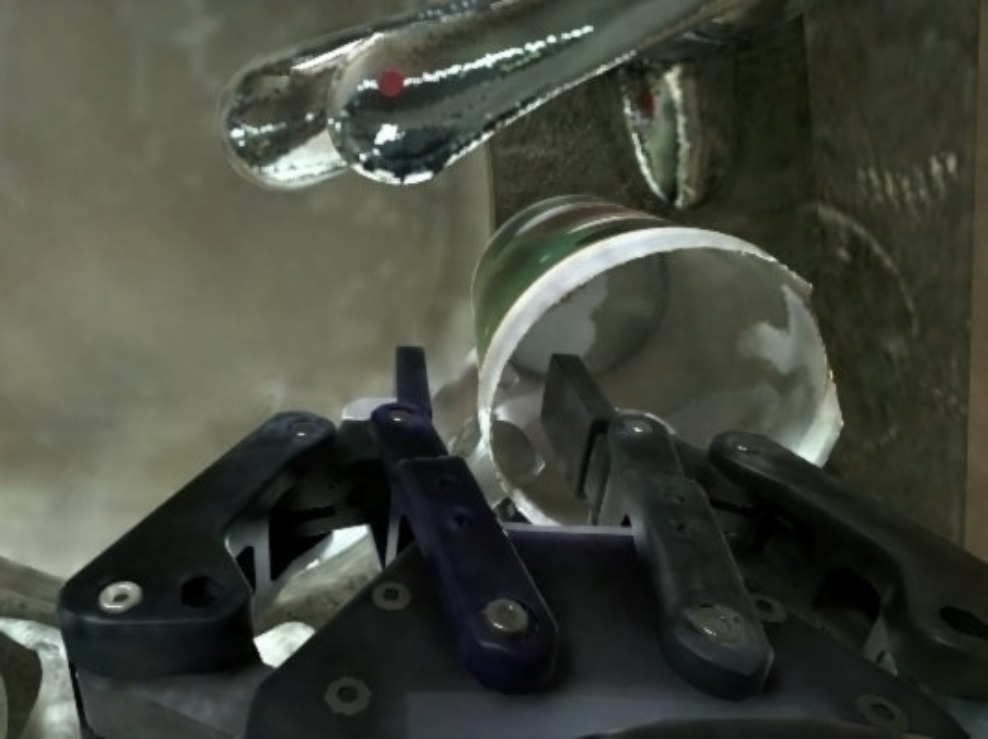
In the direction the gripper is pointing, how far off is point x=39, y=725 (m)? 0.062 meters
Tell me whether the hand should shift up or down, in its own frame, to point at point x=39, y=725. Down
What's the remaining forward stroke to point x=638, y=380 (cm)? 6.6 centimeters
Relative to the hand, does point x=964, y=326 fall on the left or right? Right
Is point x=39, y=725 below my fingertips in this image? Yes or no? Yes
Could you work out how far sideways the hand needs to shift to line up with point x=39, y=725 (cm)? Left: 20.0 centimeters
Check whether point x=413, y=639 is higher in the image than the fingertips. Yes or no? No
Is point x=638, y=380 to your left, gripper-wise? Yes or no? No
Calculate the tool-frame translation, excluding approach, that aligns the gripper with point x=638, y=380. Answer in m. Right: 0.069 meters, down: 0.031 meters
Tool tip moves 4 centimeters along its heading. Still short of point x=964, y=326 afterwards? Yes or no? No
